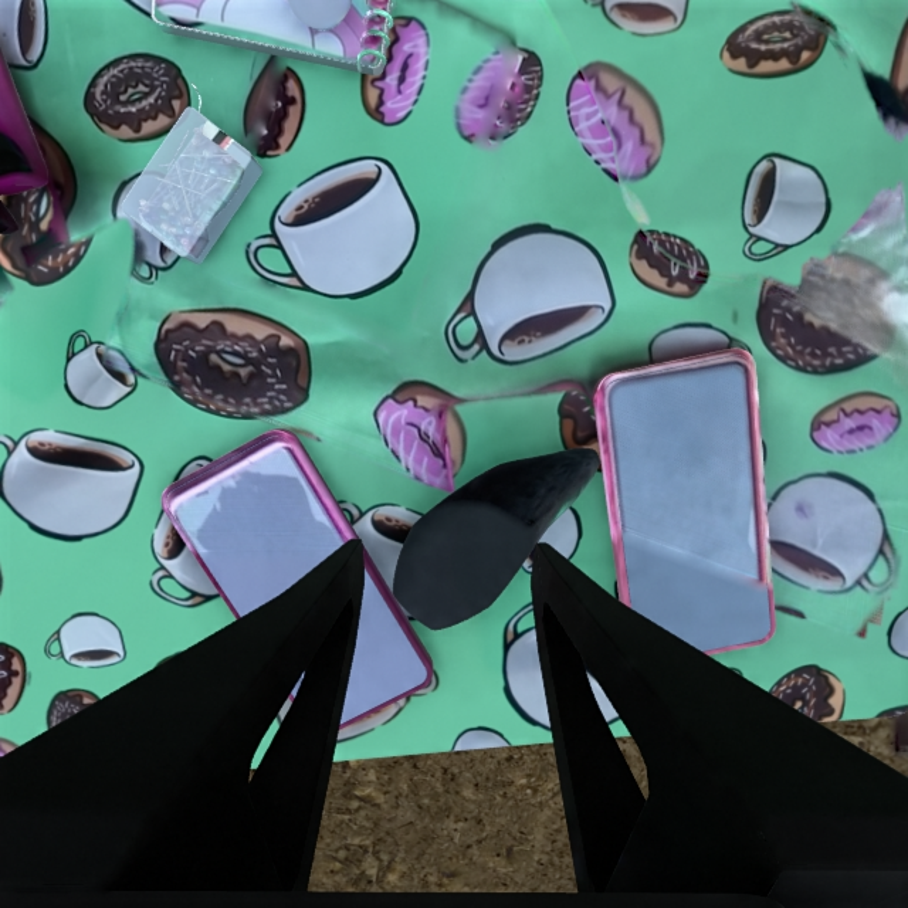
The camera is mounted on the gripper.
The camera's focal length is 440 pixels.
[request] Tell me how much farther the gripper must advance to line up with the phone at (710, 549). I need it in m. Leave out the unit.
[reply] 0.098
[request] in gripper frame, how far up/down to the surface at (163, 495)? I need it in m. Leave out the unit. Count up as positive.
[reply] -0.049
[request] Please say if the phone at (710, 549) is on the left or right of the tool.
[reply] right
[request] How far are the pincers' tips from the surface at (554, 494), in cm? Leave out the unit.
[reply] 10.8
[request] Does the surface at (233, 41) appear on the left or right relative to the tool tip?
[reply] left
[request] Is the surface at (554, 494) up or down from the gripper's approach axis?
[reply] down
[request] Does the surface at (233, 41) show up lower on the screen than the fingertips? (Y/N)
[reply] N
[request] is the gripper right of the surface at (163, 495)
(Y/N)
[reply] Y
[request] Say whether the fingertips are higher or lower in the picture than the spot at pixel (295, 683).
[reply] higher
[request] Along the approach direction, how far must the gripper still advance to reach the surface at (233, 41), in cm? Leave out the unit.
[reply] 18.4
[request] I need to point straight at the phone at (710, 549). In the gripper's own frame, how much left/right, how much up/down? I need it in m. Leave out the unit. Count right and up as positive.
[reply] 0.141, -0.080
